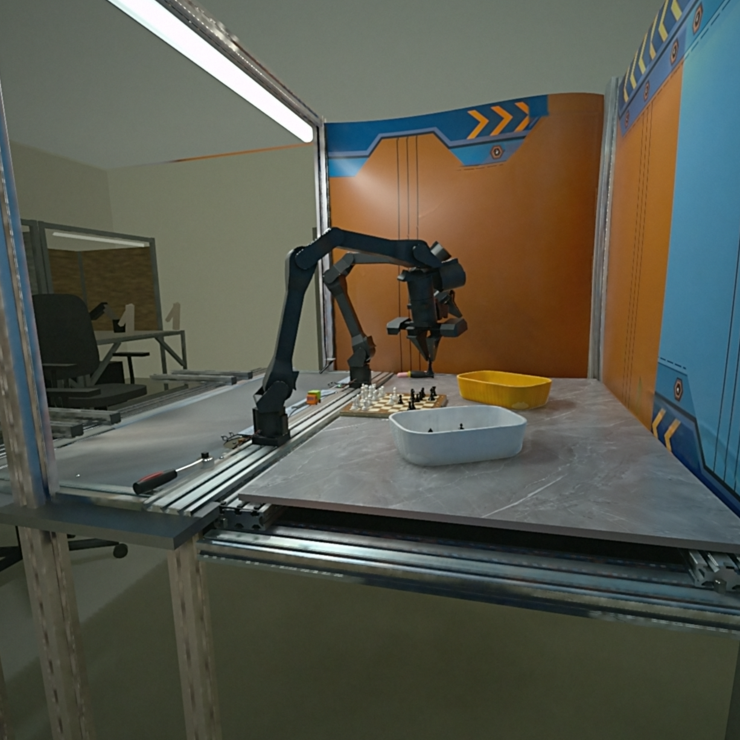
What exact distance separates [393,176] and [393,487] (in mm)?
1349

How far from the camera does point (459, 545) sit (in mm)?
654

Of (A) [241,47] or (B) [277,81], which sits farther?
(B) [277,81]

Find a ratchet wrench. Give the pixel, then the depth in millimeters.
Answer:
(205,463), 833 millimeters

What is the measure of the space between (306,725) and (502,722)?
19.37 inches

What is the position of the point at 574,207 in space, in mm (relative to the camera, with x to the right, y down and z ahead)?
(683, -542, 1554)

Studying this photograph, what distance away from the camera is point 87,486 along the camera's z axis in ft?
2.534

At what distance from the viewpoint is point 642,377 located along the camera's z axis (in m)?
1.117

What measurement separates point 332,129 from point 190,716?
70.84 inches

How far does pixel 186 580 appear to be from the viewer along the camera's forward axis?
72.0 centimetres

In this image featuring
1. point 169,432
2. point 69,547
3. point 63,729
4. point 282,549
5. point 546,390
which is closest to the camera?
point 282,549

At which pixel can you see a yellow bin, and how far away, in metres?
(489, 383), 1.225 metres

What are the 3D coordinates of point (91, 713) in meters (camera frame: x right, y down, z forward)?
(-0.497, 0.614, 0.827)

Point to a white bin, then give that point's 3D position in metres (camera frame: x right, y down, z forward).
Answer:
(488, 433), at (0.210, 0.113, 0.821)

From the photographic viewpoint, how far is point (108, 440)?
105.0 cm

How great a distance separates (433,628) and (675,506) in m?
1.084

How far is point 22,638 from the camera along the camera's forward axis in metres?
1.497

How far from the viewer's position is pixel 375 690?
4.124ft

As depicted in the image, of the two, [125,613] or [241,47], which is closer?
[241,47]

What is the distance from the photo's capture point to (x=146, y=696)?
1.263m
